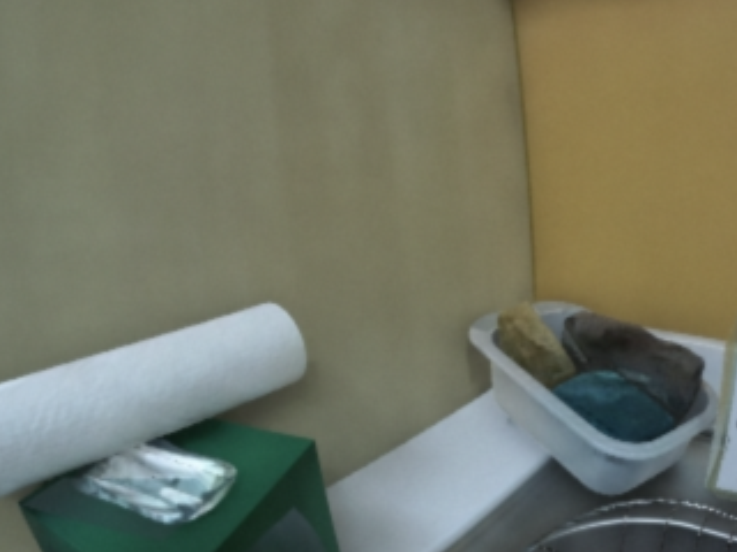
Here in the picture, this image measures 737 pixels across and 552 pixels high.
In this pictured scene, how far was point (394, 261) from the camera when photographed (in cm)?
42.7

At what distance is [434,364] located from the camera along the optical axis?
18.59 inches

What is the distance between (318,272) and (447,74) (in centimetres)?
21.7

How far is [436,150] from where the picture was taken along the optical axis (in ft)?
1.45

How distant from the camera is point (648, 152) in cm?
42.5

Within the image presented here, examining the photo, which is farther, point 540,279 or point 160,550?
point 540,279

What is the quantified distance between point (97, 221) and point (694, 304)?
48.9 centimetres

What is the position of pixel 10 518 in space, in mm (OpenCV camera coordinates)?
(-224, 148, 246)

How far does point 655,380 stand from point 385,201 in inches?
10.32

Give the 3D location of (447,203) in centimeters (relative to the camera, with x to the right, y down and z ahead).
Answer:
(7.1, -6.5, 46.0)

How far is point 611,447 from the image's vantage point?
30.8 centimetres

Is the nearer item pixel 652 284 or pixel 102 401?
pixel 102 401

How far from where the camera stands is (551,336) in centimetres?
42.7

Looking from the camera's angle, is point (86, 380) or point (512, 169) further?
point (512, 169)

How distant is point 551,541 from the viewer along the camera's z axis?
32.8cm

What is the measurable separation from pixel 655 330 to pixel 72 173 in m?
0.51

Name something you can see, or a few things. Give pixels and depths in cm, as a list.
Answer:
- white plastic tray (528, 403): 40.7 cm
- dark teal scrubber (616, 399): 36.2 cm
- white paper towel roll (12, 422): 19.6 cm

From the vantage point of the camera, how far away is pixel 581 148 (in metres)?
0.48
